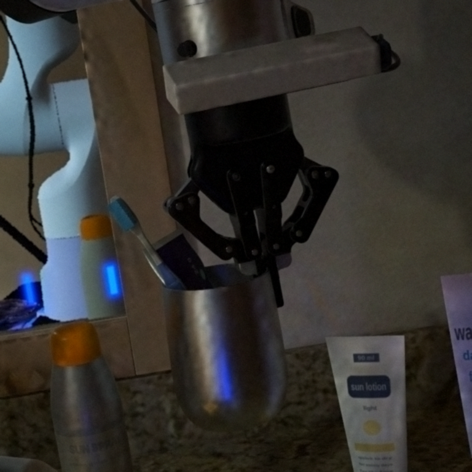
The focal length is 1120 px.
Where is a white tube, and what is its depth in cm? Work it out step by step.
Pixel: (364, 411)
Endpoints: (339, 404), (406, 403)
Span in the image = √((406 − 339)² + (404 − 403)²) = 67 px
Actual span ≈ 4.9 cm
Distance = focal length × actual span ÷ span in the image = 1120 × 4.9 ÷ 67 = 81.9 cm
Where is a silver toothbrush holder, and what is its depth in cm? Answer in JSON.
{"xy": [247, 353], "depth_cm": 78.0}
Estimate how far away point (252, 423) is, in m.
0.796
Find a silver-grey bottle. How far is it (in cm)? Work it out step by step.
Pixel: (98, 418)
Endpoints: (52, 423), (123, 411)
Span in the image = √((123 − 52)² + (423 − 411)²) = 72 px
Actual span ≈ 5.2 cm
Distance = focal length × actual span ÷ span in the image = 1120 × 5.2 ÷ 72 = 80.9 cm
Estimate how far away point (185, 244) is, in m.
0.840
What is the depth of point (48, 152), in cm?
103.6
